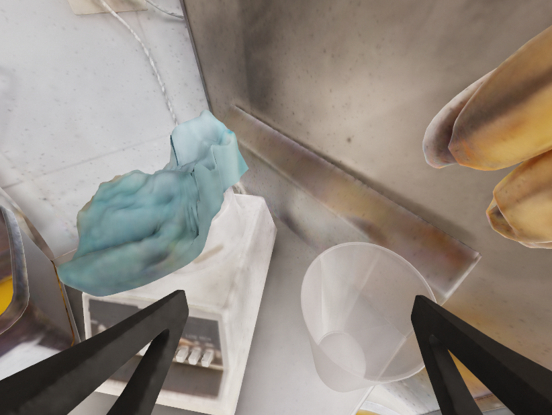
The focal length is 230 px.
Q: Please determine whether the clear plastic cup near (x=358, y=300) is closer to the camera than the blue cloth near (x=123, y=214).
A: No
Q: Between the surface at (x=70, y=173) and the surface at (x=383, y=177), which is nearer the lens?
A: Weighing the surface at (x=383, y=177) against the surface at (x=70, y=173) for camera distance, the nearer is the surface at (x=383, y=177).
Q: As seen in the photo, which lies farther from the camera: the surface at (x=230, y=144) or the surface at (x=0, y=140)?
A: Comparing the surface at (x=230, y=144) with the surface at (x=0, y=140), the object at greater depth is the surface at (x=0, y=140).
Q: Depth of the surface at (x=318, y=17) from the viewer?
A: The surface at (x=318, y=17) lies at roughly 213 mm from the camera.
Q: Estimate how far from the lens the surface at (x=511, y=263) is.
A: The surface at (x=511, y=263) sits 181 mm from the camera.
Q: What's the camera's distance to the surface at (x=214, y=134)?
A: The surface at (x=214, y=134) has a depth from the camera of 236 mm.
